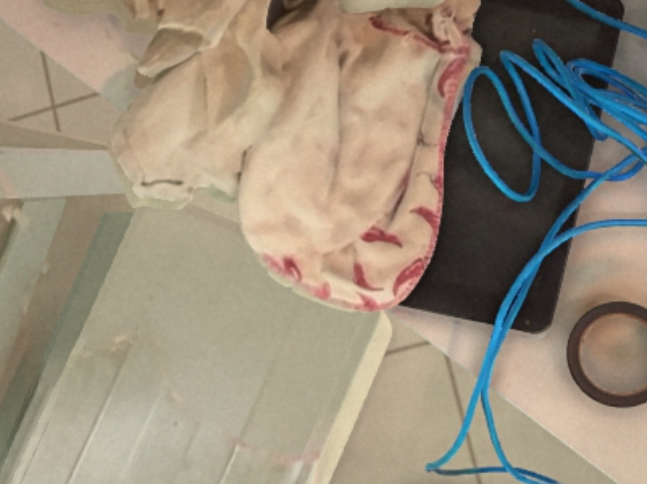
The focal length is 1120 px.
Is it the spot at pixel column 560, row 168 or the spot at pixel column 286, row 375 that's farther from the camera? Return JSON.
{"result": "spot at pixel column 286, row 375"}
Estimate the distance from the camera to the beige cloth near column 338, row 137. (in meters) Return JSON.
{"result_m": 0.599}
is the spot at pixel column 570, row 44 behind the spot at pixel column 250, row 425 depth-wise
Return JSON.
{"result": false}
What depth would a depth sensor at the camera report for the spot at pixel column 166, row 168 (meters)? Return JSON.
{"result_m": 0.605}
Depth of the spot at pixel column 139, row 236 from the viewer (meters)? Return JSON.
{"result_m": 1.174}
distance from camera to the spot at pixel column 580, row 202 (meters)? Return JSON.
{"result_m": 0.587}
Quick check: how far is the spot at pixel column 286, row 375 from the beige cloth near column 338, row 137 (meters)? Return JSON.
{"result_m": 0.558}
